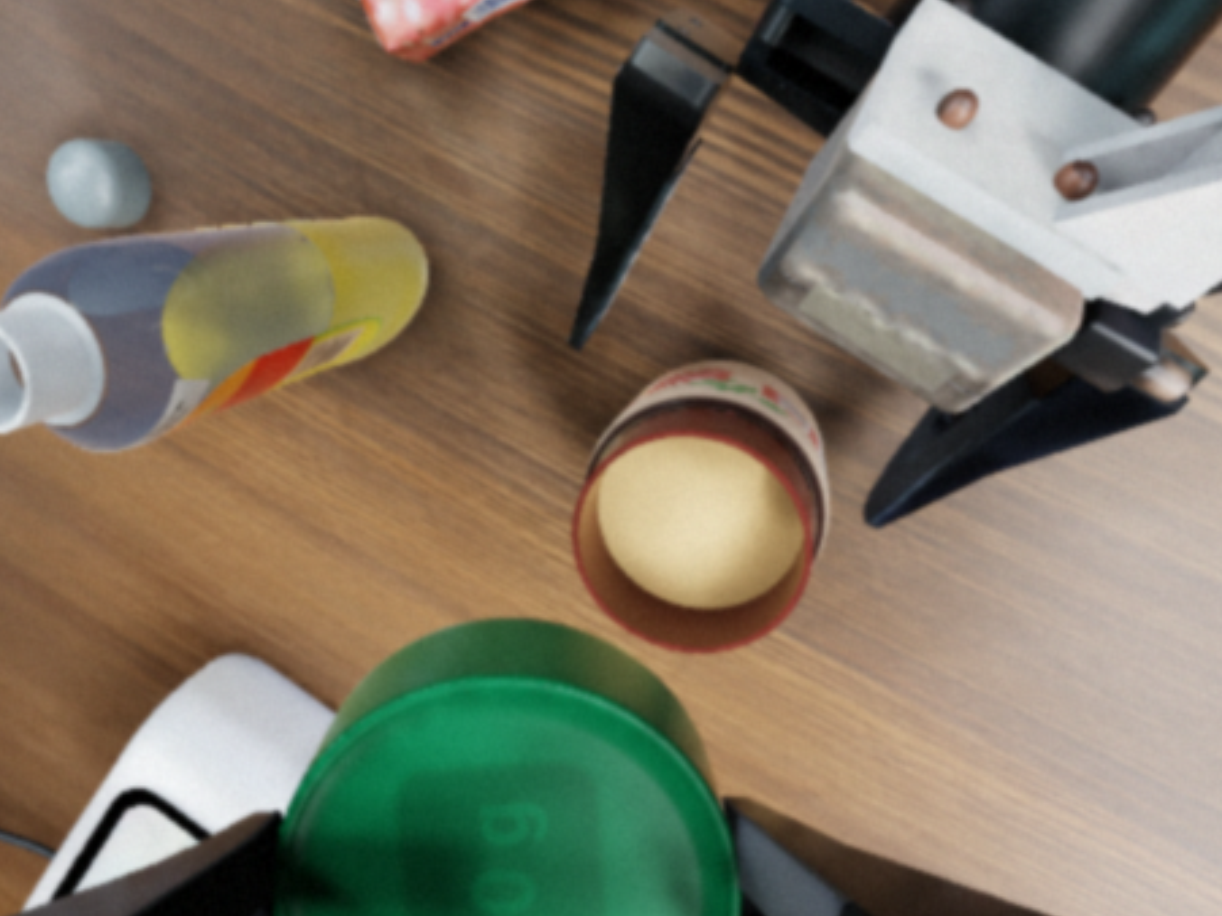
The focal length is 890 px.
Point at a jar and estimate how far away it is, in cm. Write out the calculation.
Location: (727, 510)
Edge pixels: (588, 467), (823, 545)
Size in the image = √((823 − 588)² + (545 − 467)²) = 248 px
True size ≈ 6.6 cm
Distance from the camera = focal length × true size ÷ size in the image = 890 × 6.6 ÷ 248 = 23.7 cm
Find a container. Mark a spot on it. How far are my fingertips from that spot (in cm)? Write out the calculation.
Where the fingertips would meet: at (508, 843), depth ≈ 14.1 cm
Container: at (234, 331), depth ≈ 20.3 cm
Ahead = object depth − fingertip depth = 20.3 − 14.1 = 6.2 cm
Right of the fingertips ≈ -6.4 cm
Down from the fingertips ≈ -8.9 cm
Straight-line distance = √(ahead² + right² + down²) = √(6.2² + (-6.4)² + (-8.9)²) = 12.6 cm
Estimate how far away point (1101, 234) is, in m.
0.12
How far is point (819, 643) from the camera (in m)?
0.30
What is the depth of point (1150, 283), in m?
0.12
